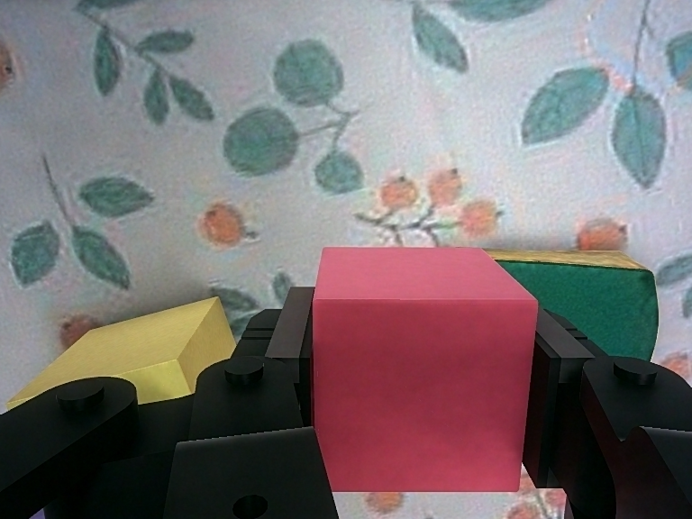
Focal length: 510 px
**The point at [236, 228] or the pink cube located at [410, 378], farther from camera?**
the point at [236, 228]

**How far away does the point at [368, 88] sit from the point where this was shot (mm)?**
235 mm

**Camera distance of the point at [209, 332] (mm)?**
233 mm

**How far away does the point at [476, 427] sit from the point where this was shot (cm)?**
8.3 cm

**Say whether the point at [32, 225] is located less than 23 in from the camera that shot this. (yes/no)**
yes

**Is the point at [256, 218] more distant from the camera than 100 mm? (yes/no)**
yes

